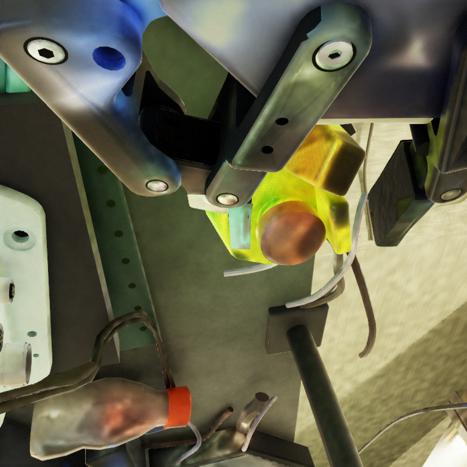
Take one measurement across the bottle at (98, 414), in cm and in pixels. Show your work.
Real size ≈ 13.5 cm
Edges: (31, 427), (190, 397)
Size in pixels = √((190 - 31)² + (427 - 397)²) = 162 px
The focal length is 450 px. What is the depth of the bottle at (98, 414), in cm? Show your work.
Depth = focal length × real size / size in pixels = 450 × 13.5 / 162 = 37.5 cm
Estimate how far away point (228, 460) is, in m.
0.513
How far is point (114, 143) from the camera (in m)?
0.098
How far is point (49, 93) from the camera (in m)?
0.084
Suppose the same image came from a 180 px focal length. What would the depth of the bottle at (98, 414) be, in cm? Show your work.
Depth = focal length × real size / size in pixels = 180 × 13.5 / 162 = 15.0 cm
